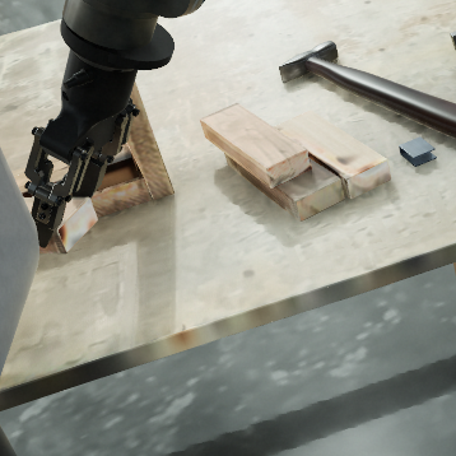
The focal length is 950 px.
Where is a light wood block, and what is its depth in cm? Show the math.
Location: (273, 158)
Edges: (239, 165), (270, 125)
Size in pixels = √((270 − 239)² + (165 − 125)²) = 51 px
Physical size ≈ 5.2 cm
Depth = focal length × physical size ÷ size in pixels = 950 × 5.2 ÷ 51 = 96.9 cm
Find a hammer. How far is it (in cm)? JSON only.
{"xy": [377, 92], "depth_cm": 103.0}
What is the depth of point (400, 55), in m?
1.150
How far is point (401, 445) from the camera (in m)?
1.651
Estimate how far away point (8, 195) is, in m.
0.393
